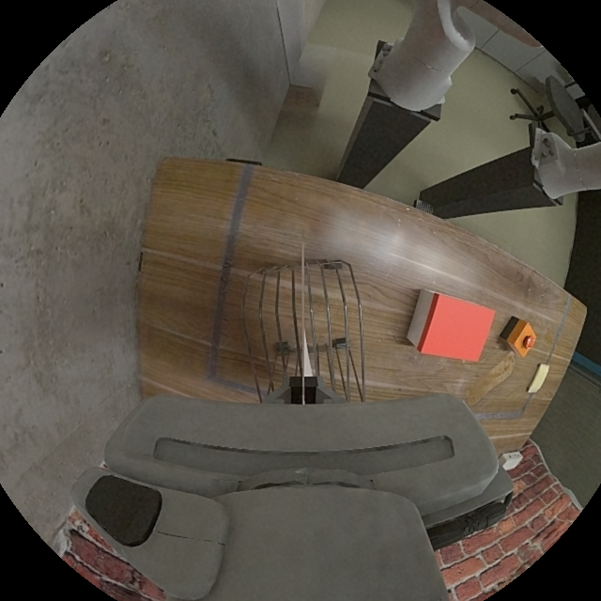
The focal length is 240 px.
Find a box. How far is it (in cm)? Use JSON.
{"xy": [419, 325], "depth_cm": 44.7}
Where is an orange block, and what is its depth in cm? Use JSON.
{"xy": [519, 340], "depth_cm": 42.1}
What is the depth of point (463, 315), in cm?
39.6
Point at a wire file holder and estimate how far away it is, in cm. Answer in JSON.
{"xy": [344, 343], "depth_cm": 48.2}
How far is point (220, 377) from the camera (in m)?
0.529
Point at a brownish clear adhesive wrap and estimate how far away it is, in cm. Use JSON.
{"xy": [507, 367], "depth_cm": 50.5}
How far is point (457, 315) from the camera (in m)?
0.396
